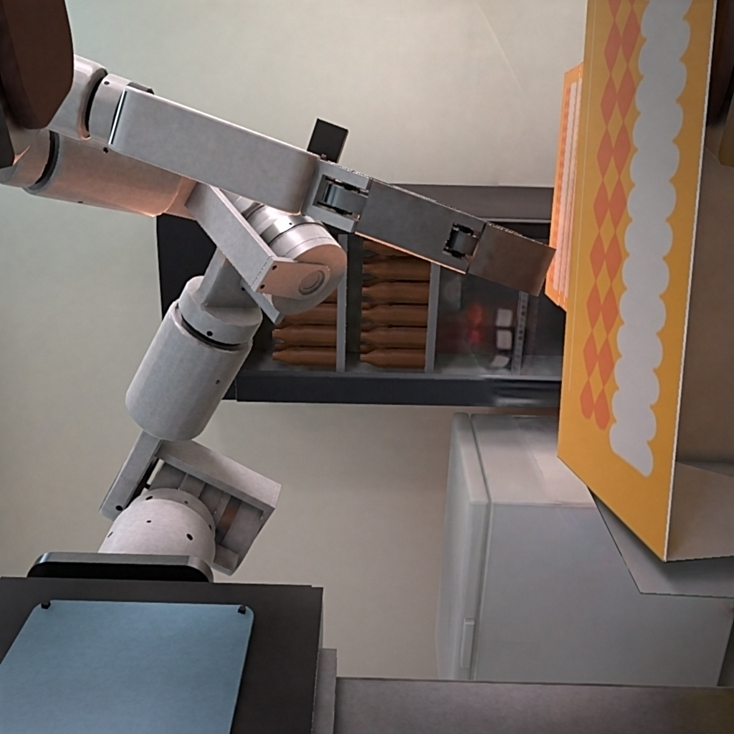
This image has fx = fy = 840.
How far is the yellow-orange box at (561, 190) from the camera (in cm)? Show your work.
Physical size ≈ 17.1 cm
Endpoints: (552, 300), (572, 69)
Size in pixels = sqrt((572 - 552)^2 + (300 - 69)^2) = 232 px
Depth = focal length * physical size / size in pixels = 840 * 17.1 / 232 = 61.9 cm
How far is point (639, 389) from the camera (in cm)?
12.8
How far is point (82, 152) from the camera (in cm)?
66.2
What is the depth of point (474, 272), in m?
0.54
